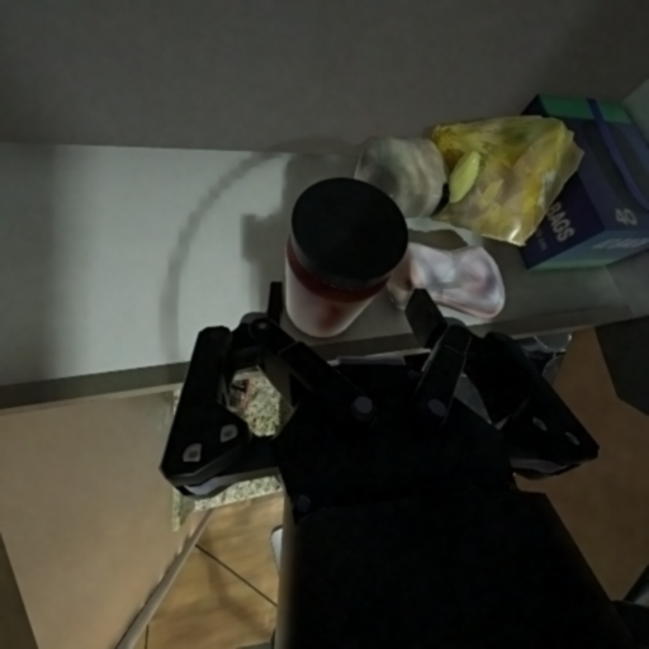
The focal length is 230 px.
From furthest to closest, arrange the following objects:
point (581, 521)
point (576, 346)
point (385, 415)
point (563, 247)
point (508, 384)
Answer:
point (576, 346) → point (563, 247) → point (581, 521) → point (508, 384) → point (385, 415)

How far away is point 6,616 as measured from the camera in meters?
0.181

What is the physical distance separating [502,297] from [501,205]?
9.1 cm

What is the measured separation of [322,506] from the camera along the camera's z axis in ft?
0.197

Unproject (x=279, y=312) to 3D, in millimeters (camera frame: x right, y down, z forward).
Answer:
(-23, -6, 118)

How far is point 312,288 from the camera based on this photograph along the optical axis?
5.26 inches

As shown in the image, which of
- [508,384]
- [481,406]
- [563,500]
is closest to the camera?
[508,384]

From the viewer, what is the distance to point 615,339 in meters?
0.307

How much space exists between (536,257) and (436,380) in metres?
0.319

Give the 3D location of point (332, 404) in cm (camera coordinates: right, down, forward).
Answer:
(0.3, 2.7, 7.5)

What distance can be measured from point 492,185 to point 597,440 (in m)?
0.294

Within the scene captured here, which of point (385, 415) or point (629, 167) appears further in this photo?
point (629, 167)

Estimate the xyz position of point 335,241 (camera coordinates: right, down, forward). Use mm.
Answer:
(6, -43, 119)

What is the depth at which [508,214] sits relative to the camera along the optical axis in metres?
0.228

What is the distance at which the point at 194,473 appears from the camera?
0.199ft

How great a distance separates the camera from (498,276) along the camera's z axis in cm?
23.7

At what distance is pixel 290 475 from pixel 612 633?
6.4 centimetres

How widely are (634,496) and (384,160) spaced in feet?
1.281

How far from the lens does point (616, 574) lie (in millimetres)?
177

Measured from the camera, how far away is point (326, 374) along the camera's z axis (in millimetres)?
83

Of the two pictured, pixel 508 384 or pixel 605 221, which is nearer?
pixel 508 384

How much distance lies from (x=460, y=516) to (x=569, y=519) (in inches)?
12.54
